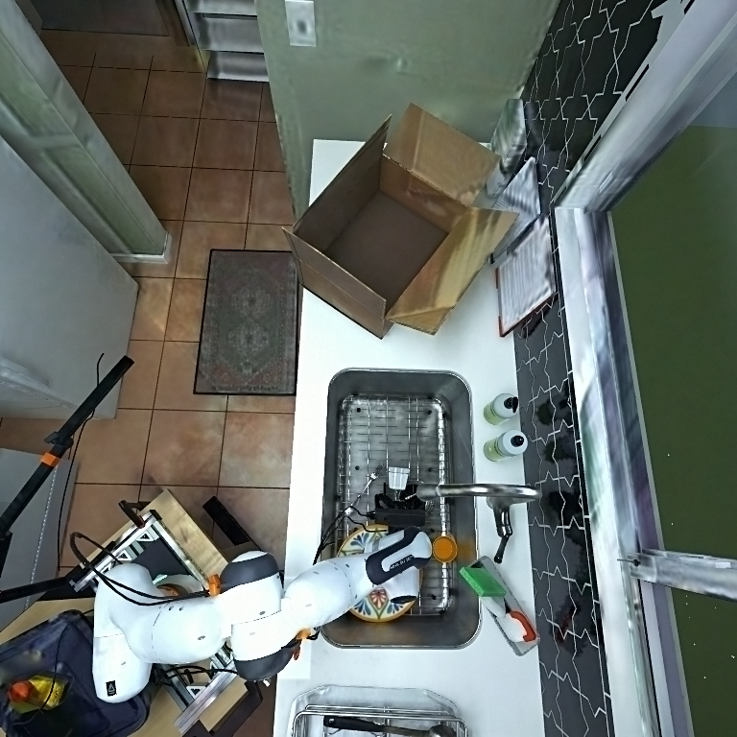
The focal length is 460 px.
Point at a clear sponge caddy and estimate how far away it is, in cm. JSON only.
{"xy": [509, 602], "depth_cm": 116.3}
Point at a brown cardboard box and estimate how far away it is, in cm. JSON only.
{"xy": [363, 259], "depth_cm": 144.5}
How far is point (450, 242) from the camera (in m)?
1.270
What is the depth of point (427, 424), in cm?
155.1
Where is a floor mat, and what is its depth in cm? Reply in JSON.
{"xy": [232, 333], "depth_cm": 231.3}
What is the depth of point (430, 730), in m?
1.067
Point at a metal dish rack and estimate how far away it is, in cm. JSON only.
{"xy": [412, 716], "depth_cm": 99.2}
